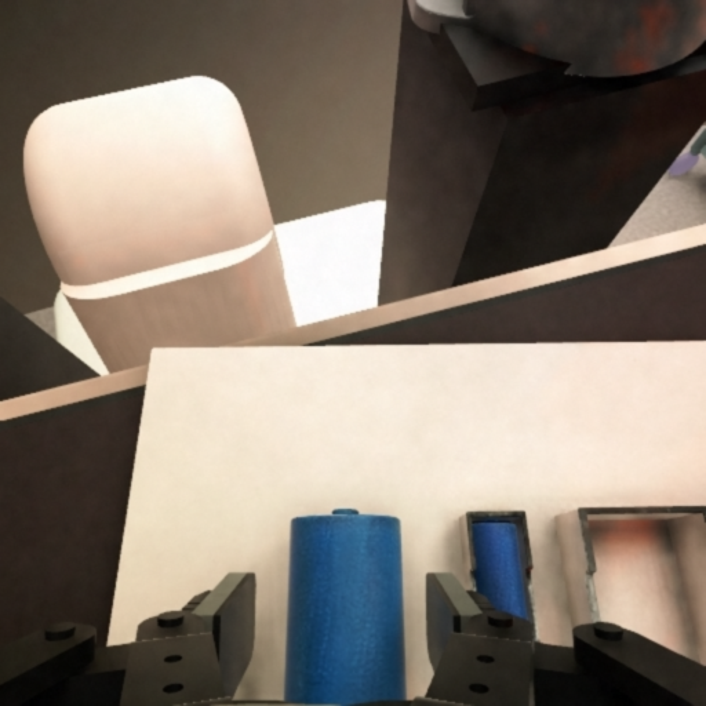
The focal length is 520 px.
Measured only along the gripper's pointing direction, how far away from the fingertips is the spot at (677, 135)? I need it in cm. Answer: 14.2
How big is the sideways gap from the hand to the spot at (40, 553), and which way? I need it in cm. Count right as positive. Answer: -10.1
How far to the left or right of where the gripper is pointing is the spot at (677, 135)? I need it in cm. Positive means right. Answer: +19.8
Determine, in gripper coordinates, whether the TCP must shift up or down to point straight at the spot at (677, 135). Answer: up
